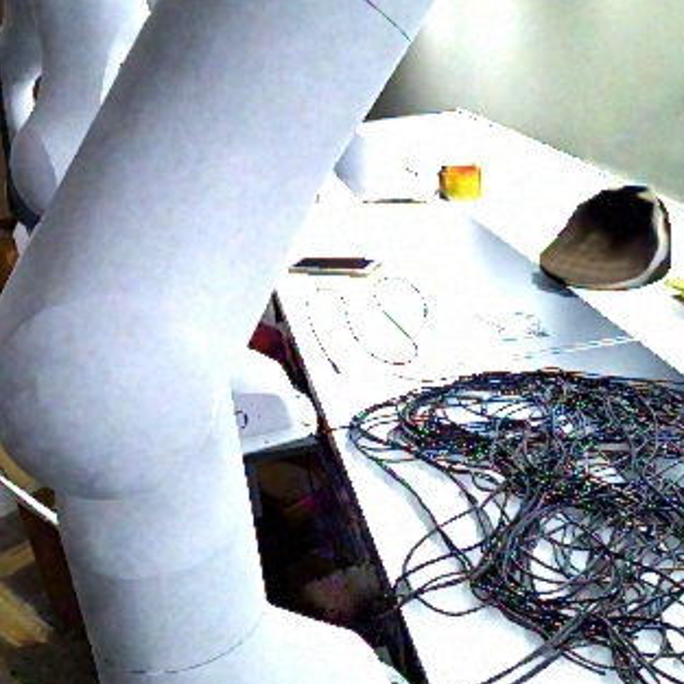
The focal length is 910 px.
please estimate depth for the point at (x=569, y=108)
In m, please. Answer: 2.26 meters
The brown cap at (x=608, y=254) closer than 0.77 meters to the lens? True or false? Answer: false
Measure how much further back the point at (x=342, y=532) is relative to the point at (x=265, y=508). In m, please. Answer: 0.41 meters
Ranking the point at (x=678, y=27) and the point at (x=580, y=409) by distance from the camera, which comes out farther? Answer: the point at (x=678, y=27)
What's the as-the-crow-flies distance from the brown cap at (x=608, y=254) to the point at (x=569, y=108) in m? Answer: 0.96 meters
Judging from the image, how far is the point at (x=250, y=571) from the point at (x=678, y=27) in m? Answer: 1.56 meters
